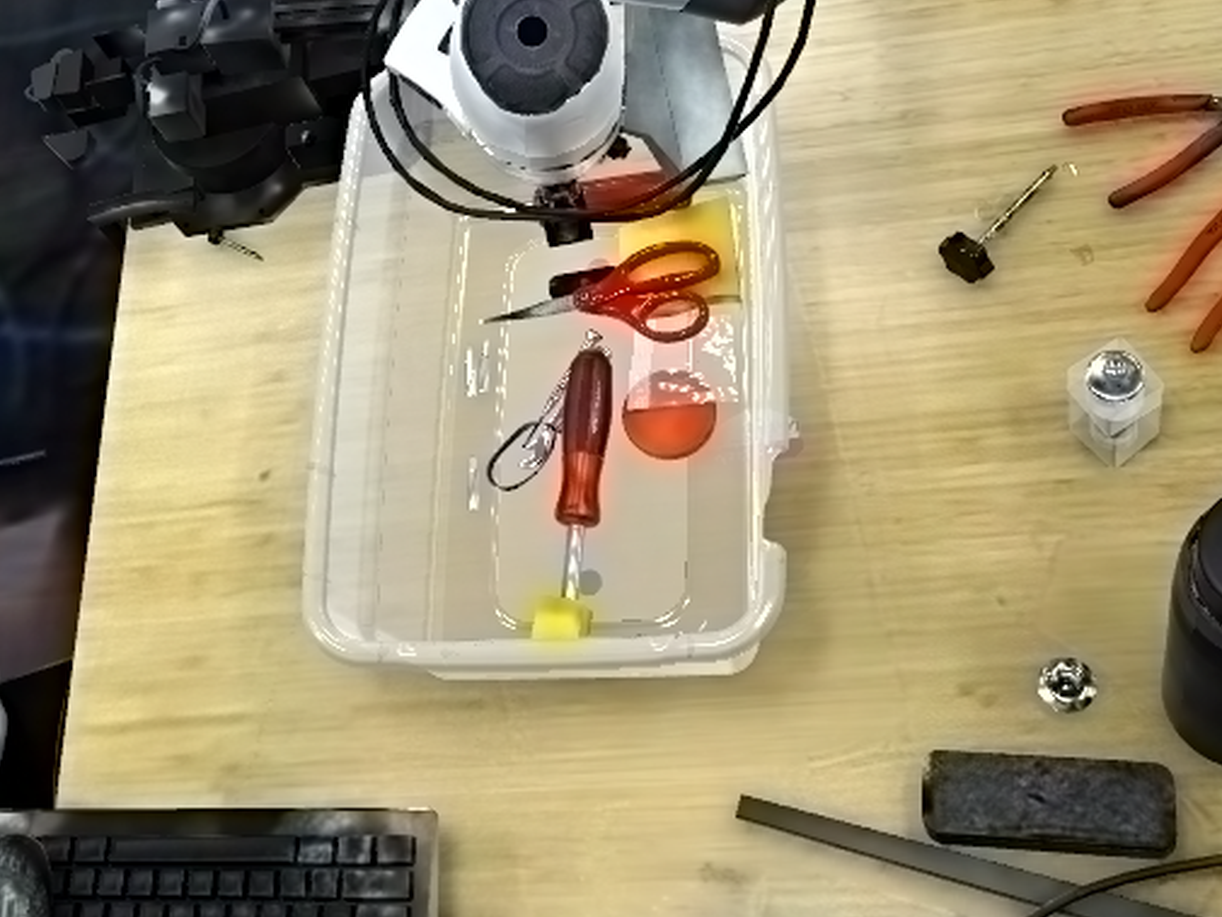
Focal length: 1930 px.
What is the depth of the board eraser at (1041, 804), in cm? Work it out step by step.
Physical span: about 12.8 cm
Edges: (922, 797), (1176, 812)
Span in pixels = sqrt((1176 - 922)^2 + (812 - 797)^2) = 254 px
Distance from the camera = focal length * physical span / span in pixels = 1930 * 12.8 / 254 = 97.3 cm
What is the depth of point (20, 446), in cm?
231.6
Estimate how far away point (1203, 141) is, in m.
1.207
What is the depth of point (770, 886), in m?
1.070
